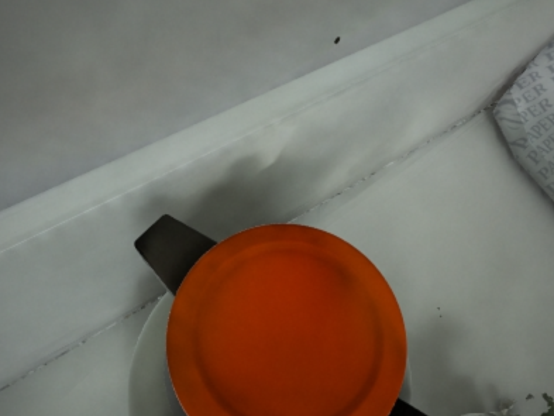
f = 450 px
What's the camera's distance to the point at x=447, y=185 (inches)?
16.8 in
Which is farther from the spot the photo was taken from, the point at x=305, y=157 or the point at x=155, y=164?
the point at x=305, y=157
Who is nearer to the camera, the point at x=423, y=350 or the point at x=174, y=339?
the point at x=174, y=339
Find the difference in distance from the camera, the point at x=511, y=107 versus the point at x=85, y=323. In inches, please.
5.1 in
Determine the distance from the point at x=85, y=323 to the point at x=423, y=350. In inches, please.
9.9 in
